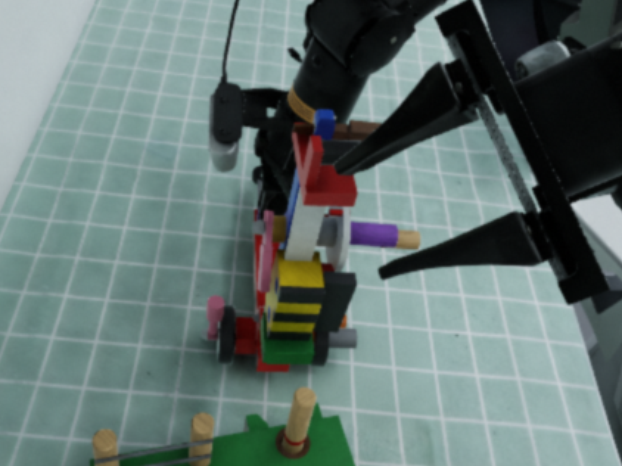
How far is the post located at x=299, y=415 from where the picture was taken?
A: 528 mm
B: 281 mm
A
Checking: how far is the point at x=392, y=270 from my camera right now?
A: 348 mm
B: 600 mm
A
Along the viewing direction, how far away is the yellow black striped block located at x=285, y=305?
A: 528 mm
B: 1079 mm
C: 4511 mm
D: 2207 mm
A
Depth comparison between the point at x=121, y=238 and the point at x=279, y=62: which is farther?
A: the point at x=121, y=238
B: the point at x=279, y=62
B
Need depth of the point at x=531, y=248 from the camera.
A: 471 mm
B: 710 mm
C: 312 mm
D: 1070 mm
C
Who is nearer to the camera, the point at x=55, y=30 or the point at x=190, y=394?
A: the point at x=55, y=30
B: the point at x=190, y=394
B
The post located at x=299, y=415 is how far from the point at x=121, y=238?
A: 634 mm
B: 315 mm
B
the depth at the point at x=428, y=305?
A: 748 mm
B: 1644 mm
A
